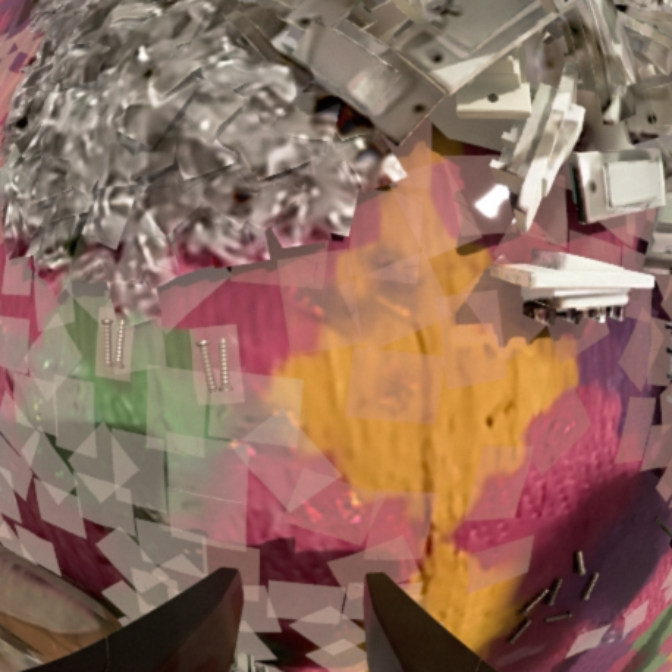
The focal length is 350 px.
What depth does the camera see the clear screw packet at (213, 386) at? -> 9.6 centimeters
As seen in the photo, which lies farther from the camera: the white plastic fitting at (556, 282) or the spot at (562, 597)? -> the spot at (562, 597)
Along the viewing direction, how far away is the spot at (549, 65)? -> 8.1 centimeters
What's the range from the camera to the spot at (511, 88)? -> 7.8 centimeters
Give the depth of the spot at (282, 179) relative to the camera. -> 9.7 centimeters
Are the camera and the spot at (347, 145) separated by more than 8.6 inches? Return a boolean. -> false
